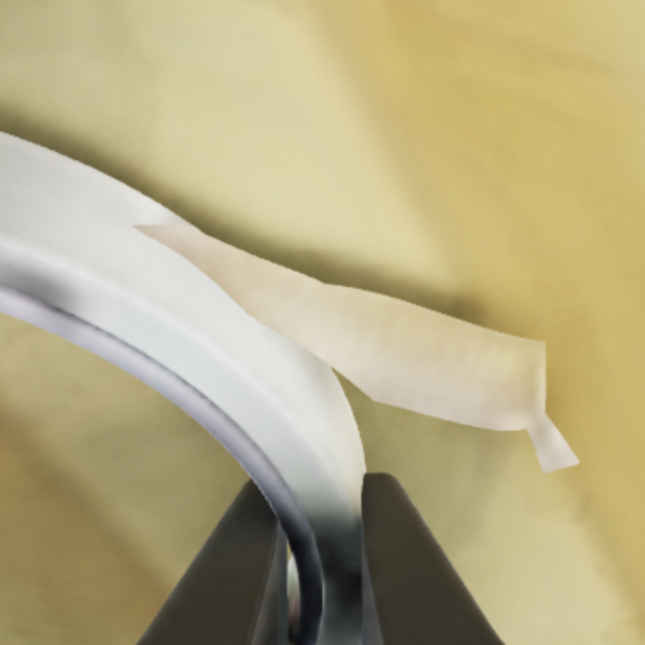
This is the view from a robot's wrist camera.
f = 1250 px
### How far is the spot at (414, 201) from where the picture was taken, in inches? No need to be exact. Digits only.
4

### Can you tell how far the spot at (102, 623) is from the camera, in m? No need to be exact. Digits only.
0.15

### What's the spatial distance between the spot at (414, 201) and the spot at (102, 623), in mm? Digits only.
71

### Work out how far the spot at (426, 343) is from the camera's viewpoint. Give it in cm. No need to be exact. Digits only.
10

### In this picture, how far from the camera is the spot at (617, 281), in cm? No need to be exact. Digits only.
11

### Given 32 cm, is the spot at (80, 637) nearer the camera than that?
yes

